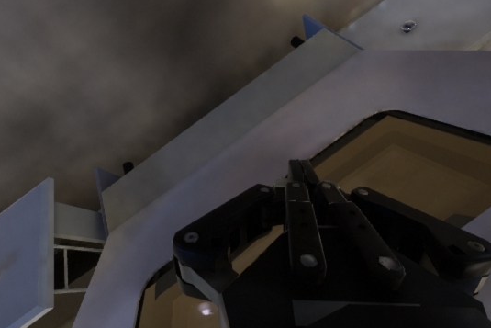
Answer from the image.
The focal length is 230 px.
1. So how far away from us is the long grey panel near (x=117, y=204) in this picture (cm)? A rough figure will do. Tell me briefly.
From the viewpoint of this photo, the long grey panel near (x=117, y=204) is 56 cm away.
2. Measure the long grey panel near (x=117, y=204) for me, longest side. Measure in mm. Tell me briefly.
Physically, the long grey panel near (x=117, y=204) is about 717 mm in length.
